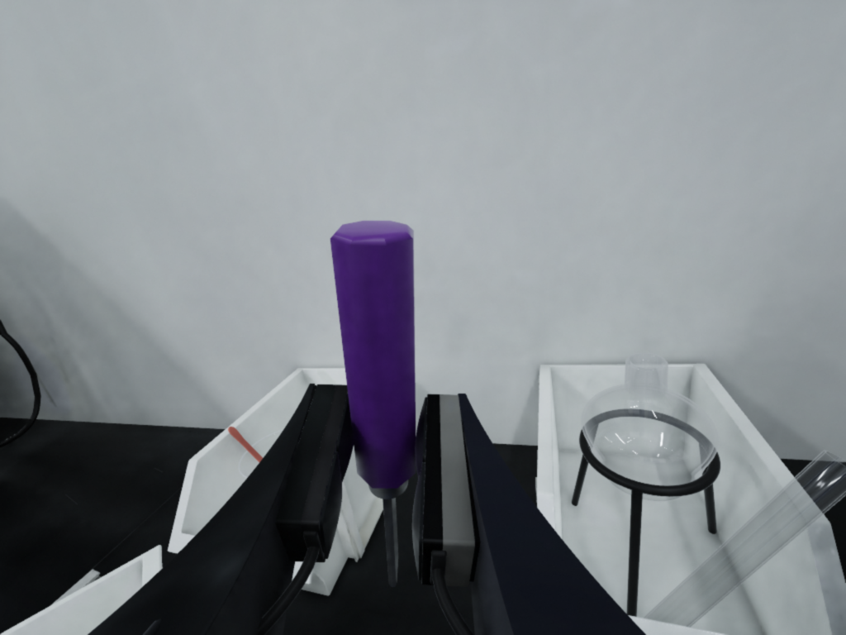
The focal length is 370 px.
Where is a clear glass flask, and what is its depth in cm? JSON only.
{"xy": [677, 447], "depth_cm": 20.7}
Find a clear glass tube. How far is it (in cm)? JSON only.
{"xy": [686, 598], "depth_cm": 22.3}
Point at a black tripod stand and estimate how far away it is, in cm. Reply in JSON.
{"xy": [633, 576], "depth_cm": 23.4}
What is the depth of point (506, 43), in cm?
30.0
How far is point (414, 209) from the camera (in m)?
0.373
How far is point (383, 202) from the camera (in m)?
0.379
